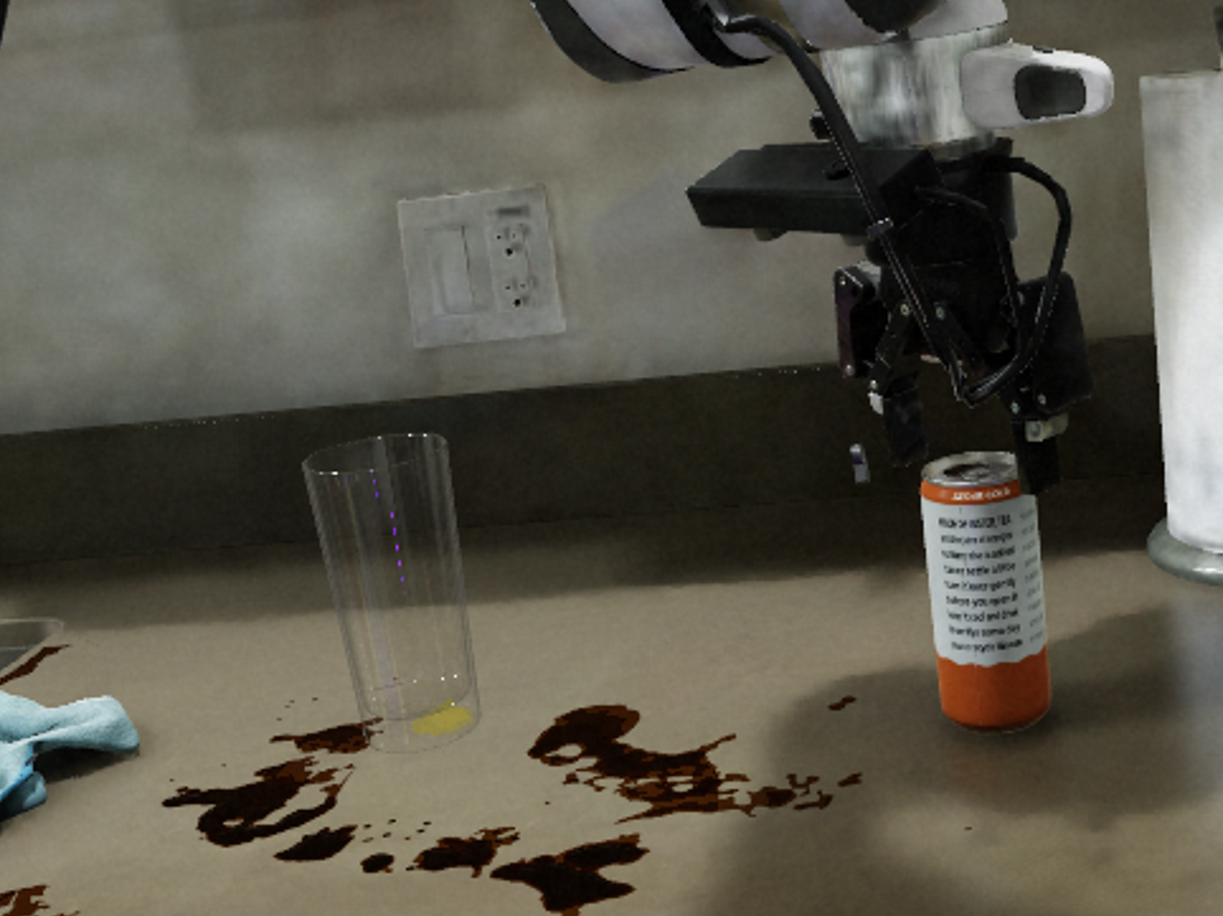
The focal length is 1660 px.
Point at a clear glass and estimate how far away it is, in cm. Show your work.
Location: (386, 523)
Endpoints: (370, 437), (440, 745)
Size in the image = sqrt((440 - 370)**2 + (745 - 437)**2) = 316 px
Physical size ~ 17.2 cm
Distance = focal length * physical size / size in the image = 1660 * 17.2 / 316 = 90.4 cm
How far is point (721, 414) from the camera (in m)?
1.251
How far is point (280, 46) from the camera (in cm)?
122.9
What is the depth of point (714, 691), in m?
0.926
